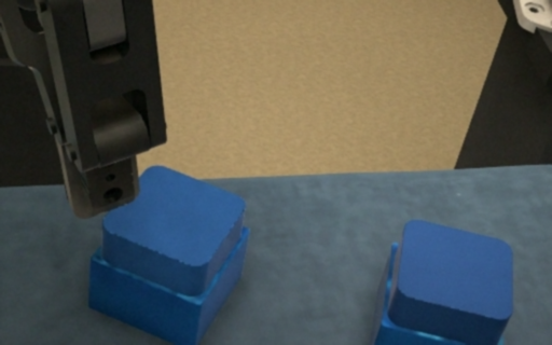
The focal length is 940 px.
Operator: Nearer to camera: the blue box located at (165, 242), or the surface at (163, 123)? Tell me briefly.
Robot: the surface at (163, 123)
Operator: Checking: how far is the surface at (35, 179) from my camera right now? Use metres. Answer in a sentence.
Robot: It's roughly 0.735 meters from the lens.
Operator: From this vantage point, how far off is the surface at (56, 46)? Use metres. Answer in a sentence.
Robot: The camera is 0.219 meters from the surface at (56, 46).
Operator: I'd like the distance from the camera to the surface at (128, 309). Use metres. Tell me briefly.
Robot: Roughly 0.495 meters.
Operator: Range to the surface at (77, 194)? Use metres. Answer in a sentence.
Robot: It's 0.289 meters away.
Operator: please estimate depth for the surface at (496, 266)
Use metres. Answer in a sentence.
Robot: Its depth is about 0.491 meters.
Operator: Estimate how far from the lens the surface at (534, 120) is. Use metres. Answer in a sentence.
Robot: The camera is 0.798 meters from the surface at (534, 120).
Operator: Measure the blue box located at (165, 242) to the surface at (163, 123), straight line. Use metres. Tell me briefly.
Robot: Just about 0.227 meters.
